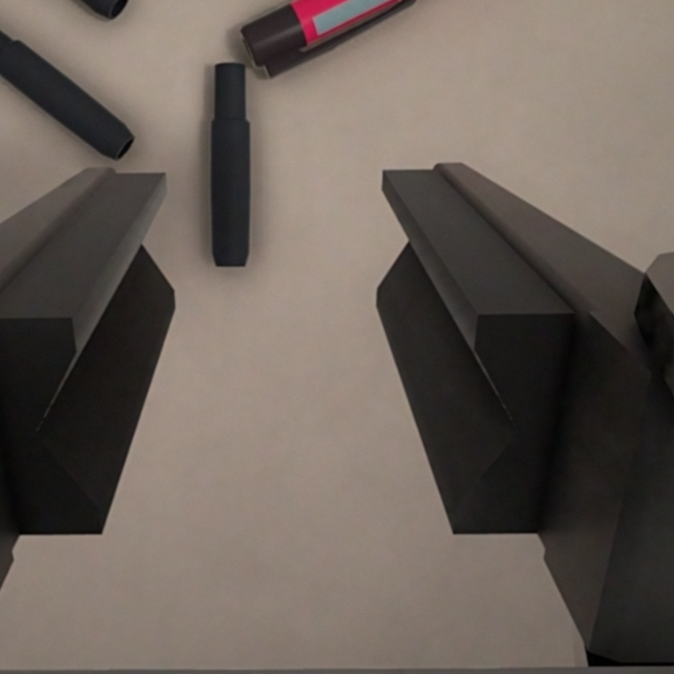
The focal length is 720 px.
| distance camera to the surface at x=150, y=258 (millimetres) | 107 |
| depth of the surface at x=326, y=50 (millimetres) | 177 |
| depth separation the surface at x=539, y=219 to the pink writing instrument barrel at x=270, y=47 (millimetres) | 95 |
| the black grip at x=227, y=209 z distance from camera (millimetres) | 177 |
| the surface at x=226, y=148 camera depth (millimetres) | 175 |
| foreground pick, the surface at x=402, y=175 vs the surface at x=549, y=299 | surface at x=549, y=299 |
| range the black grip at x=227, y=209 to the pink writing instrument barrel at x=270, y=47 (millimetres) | 41 |
